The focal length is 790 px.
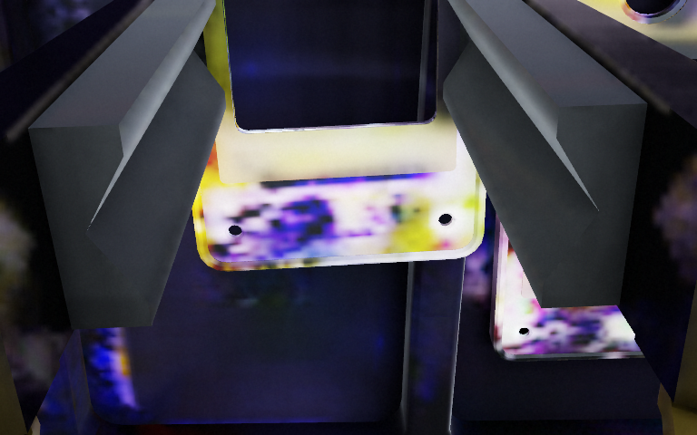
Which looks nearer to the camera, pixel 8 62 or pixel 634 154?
pixel 634 154

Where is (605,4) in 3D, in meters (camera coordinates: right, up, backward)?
(0.049, 0.041, -0.152)

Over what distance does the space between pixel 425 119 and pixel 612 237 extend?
8.7cm

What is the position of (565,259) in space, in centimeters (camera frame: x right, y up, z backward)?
(2.0, -0.4, -7.3)

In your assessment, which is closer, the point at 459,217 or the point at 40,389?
the point at 40,389

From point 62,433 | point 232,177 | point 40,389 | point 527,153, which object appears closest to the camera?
point 40,389

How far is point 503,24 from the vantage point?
3.76 inches

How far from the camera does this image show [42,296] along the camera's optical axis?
6.7 centimetres

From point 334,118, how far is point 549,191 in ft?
0.299

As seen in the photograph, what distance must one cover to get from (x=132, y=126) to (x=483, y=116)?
54 mm

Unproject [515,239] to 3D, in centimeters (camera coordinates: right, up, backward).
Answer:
(1.8, -0.2, -8.5)

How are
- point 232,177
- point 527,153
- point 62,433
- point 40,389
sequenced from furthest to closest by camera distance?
point 62,433 → point 232,177 → point 527,153 → point 40,389

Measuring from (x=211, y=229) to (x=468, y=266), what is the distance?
0.067m

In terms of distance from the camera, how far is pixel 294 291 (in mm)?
186

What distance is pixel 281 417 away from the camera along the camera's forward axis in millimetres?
202

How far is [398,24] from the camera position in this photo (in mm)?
159

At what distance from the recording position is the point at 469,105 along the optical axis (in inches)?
4.59

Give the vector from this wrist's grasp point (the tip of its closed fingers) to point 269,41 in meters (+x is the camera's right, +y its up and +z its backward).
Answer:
(-0.013, 0.007, -0.029)

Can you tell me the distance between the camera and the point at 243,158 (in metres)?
0.139

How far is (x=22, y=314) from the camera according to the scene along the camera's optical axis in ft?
0.207

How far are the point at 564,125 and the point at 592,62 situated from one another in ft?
0.048

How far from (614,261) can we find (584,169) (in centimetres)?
1.0

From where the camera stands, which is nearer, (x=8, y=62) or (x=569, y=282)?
(x=569, y=282)

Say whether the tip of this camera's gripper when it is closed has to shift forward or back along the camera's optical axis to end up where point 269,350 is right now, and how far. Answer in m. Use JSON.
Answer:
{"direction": "forward", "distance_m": 0.062}

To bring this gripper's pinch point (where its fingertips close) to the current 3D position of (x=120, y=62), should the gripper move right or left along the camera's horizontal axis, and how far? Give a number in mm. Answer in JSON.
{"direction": "left", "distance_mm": 22}

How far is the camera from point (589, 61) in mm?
79

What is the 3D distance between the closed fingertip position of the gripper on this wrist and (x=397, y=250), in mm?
41
